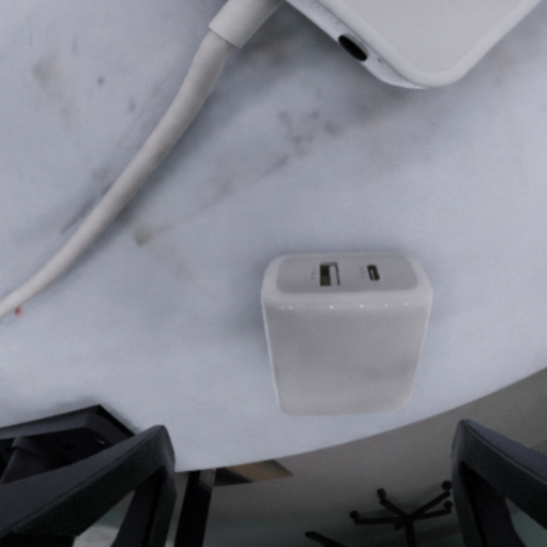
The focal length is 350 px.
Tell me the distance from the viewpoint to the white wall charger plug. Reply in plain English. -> The camera's distance to the white wall charger plug comes out to 9.5 centimetres.
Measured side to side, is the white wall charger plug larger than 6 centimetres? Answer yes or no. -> no
